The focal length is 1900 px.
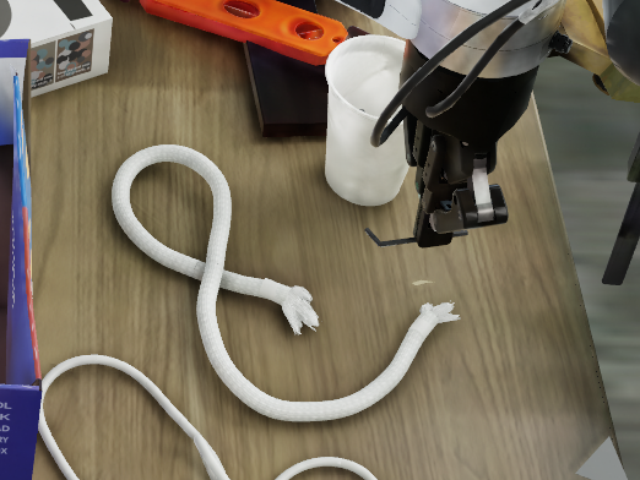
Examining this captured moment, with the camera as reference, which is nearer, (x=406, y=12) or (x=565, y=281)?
(x=406, y=12)

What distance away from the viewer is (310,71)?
4.909ft

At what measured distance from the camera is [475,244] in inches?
55.75

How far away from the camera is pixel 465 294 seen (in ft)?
4.53

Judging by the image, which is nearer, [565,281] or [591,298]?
[565,281]

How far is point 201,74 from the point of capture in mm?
1500

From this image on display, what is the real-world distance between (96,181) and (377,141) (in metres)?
0.43

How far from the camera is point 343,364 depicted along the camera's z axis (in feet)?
4.34

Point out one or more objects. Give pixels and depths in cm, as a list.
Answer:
- orange spirit level (217, 6): 151.7 cm
- black block (299, 94): 147.7 cm
- thin white rope (207, 456): 119.9 cm
- thick white rope (237, 381): 127.6 cm

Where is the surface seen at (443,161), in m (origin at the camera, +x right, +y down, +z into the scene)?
(0.071, -0.046, 1.099)

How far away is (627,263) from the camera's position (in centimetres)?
147.0

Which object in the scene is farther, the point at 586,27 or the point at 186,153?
the point at 186,153

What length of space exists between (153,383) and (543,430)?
269 mm

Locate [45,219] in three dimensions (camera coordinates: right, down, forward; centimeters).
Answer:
(-19.9, -1.5, 137.6)

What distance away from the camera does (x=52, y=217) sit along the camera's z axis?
1.38 metres

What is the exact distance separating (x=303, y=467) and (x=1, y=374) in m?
0.21

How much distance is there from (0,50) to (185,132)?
0.31m

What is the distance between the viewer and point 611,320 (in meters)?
2.19
